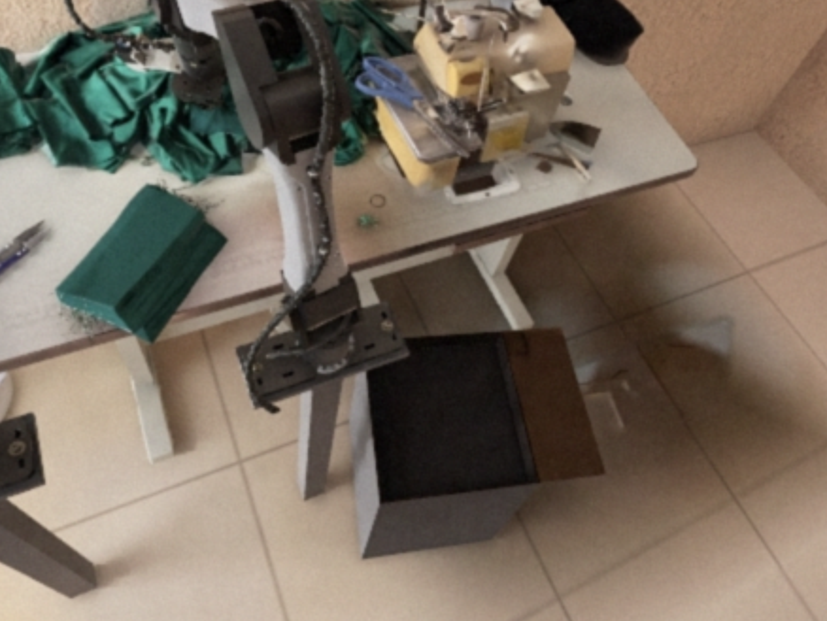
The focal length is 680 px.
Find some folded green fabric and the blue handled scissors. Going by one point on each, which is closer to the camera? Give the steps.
Folded green fabric: pixel (144, 246), depth ≈ 88.3 cm
Blue handled scissors: pixel (405, 91), depth ≈ 106.4 cm
Compare the depths: 88.3 < 106.4
Closer to the camera: folded green fabric
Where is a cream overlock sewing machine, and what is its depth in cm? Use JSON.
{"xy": [512, 63], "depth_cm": 104.7}
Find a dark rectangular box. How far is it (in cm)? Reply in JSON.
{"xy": [554, 446], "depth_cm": 122.6}
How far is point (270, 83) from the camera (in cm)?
61.1
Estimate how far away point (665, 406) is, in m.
1.753
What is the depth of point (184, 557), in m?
1.333
